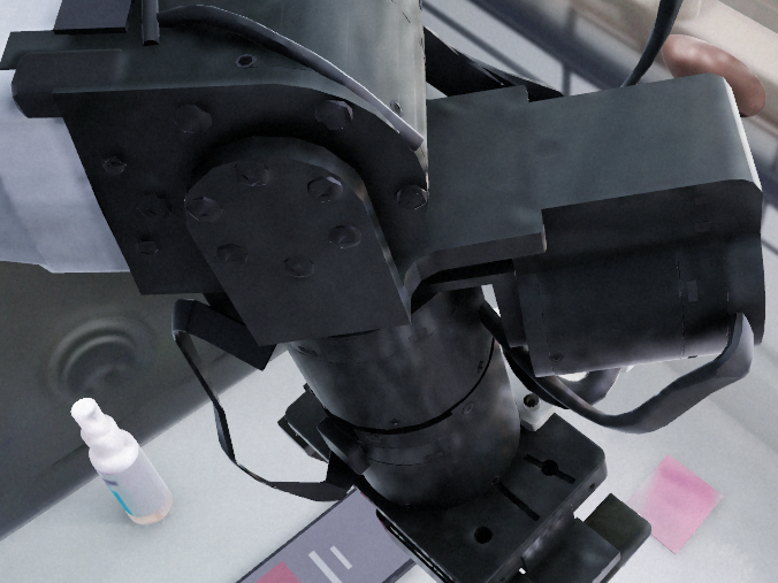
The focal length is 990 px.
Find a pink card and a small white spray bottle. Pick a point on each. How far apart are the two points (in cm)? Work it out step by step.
Pink card: pixel (670, 481), depth ≈ 61.7 cm
Small white spray bottle: pixel (127, 467), depth ≈ 57.3 cm
Gap in the image plane ≈ 32.5 cm
Depth gap = 61.7 - 57.3 = 4.4 cm
Straight-line distance = √(gap in the image plane² + depth gap²) = √(32.5² + 4.4²) = 32.8 cm
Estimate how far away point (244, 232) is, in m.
0.191
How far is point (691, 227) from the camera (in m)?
0.227
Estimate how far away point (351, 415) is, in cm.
27.4
